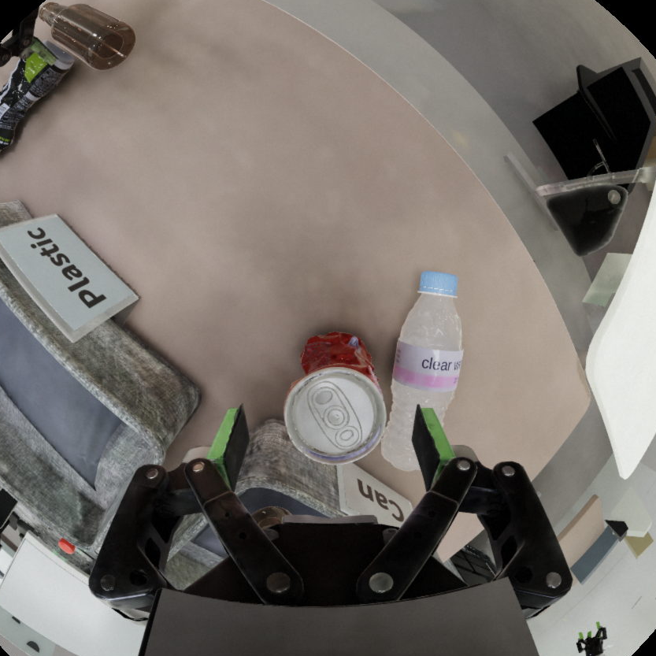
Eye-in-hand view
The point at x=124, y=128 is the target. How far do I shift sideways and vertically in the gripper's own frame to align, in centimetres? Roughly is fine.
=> left 18 centimetres, then up 20 centimetres
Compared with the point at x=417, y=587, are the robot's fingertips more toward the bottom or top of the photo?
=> top
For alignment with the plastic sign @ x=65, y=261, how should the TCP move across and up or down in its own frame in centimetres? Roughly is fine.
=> left 20 centimetres, then up 9 centimetres
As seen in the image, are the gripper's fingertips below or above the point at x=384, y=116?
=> below
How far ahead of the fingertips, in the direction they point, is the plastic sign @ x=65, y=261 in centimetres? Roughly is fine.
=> roughly 4 centimetres
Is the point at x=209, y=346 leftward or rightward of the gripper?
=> left
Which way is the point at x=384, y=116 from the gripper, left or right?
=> right
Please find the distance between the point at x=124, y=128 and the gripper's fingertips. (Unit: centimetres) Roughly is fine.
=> roughly 29 centimetres
